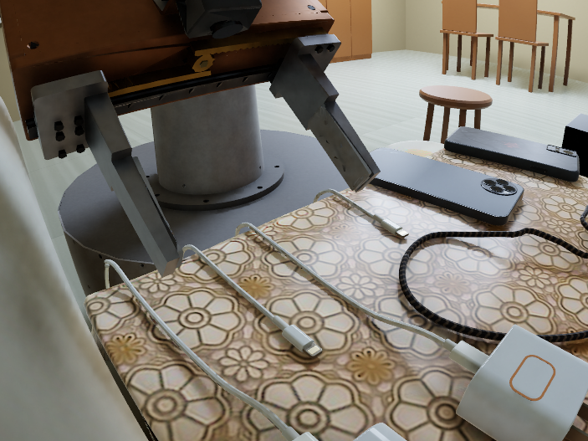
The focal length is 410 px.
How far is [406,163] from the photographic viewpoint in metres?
0.347

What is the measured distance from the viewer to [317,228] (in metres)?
0.270

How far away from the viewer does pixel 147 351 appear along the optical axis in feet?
0.553

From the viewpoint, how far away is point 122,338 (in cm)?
17.4

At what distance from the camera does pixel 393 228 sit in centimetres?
25.7

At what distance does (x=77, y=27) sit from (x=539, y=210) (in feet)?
1.067

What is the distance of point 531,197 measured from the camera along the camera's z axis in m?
0.303

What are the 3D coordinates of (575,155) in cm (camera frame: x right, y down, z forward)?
(29.9, -6.2, 35.3)

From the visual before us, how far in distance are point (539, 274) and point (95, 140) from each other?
0.245 m

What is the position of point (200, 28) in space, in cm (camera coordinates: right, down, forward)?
(-3.3, -7.0, 13.3)

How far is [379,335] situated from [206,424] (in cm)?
8.9

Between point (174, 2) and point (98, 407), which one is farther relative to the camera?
point (174, 2)

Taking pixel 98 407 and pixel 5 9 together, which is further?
pixel 5 9

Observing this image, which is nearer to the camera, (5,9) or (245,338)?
(5,9)

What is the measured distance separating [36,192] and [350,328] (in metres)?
1.707

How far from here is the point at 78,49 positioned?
121 mm

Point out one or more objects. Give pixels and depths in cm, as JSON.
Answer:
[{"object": "phone cable plug", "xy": [302, 339], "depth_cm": 17.5}, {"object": "white charger", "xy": [544, 376], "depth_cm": 12.1}, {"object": "blue phone", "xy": [456, 195], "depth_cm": 29.0}, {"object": "black braided cable", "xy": [474, 332], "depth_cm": 17.5}, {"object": "black phone", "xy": [483, 149], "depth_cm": 37.0}, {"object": "white cable", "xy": [232, 391], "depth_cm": 14.3}]

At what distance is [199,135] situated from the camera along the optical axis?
1.829 ft
